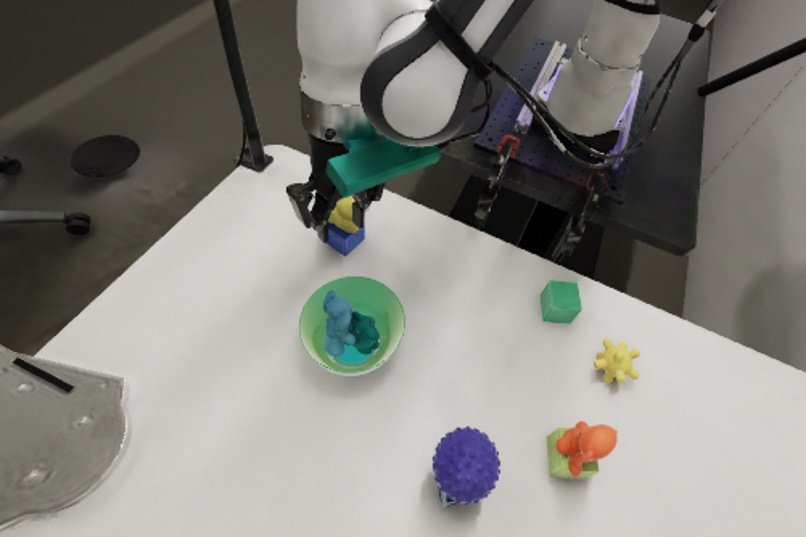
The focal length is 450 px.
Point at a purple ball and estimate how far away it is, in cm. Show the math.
Location: (468, 454)
Edges: (432, 465), (499, 465)
Size in pixels = 499 - 432 = 67 px
Physical size ~ 8.1 cm
Distance from the camera = focal length * physical size / size in pixels = 450 * 8.1 / 67 = 54.4 cm
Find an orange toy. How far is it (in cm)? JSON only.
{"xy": [586, 446], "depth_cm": 57.4}
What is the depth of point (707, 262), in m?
1.60
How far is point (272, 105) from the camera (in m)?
1.91
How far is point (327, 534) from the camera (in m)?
0.58
